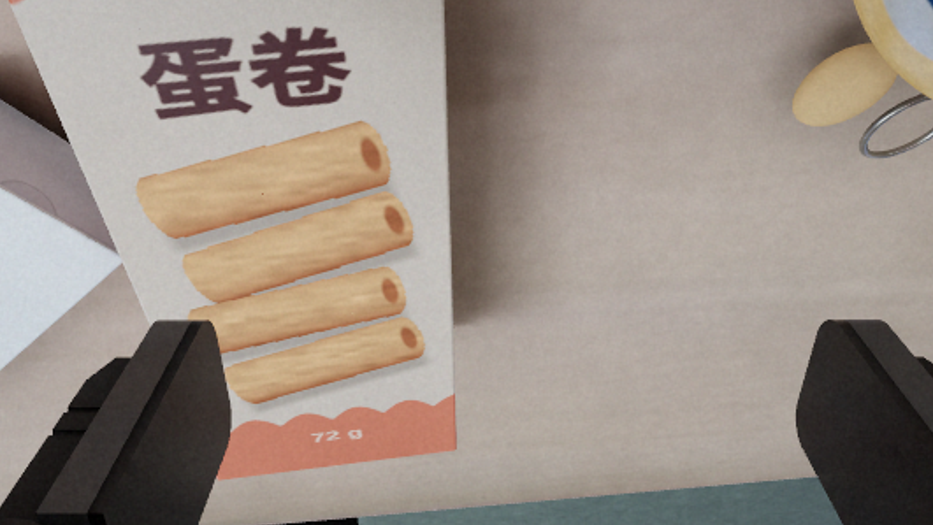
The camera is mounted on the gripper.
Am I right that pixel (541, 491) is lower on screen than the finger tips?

yes

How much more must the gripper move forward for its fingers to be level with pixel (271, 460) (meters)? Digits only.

0.096

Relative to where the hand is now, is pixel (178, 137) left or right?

left

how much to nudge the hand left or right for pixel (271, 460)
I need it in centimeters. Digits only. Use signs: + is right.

-7.2

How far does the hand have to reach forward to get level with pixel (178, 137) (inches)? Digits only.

2.7

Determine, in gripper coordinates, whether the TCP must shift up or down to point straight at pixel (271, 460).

down

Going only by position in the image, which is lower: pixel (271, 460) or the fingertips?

pixel (271, 460)

